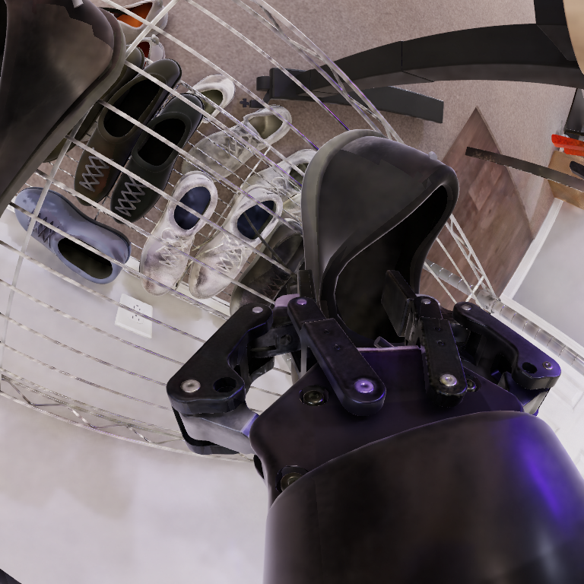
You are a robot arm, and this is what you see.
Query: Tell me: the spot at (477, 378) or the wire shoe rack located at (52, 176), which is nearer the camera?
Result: spot at (477, 378)
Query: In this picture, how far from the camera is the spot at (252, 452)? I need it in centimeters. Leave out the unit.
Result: 7.8
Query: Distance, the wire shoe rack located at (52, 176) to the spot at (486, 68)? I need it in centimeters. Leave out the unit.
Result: 42.9
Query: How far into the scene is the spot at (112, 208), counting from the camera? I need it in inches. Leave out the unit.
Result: 18.9
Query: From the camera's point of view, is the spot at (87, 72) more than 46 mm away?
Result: yes
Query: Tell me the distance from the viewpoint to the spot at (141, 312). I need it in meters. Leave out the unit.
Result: 0.553
